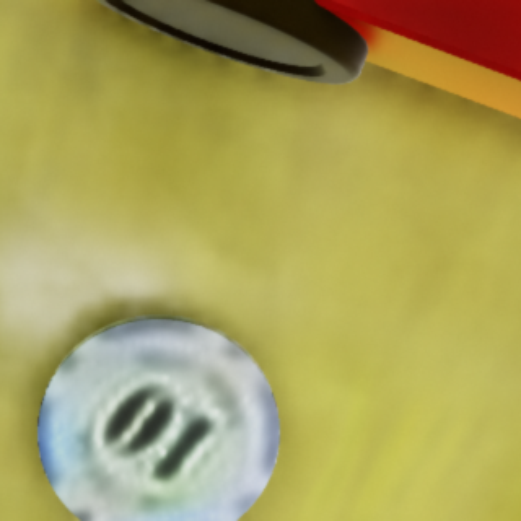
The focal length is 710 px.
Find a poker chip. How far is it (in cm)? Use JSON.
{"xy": [161, 446], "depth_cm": 11.8}
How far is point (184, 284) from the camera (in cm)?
11.7
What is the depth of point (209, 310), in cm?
11.8
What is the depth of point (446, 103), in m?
0.113
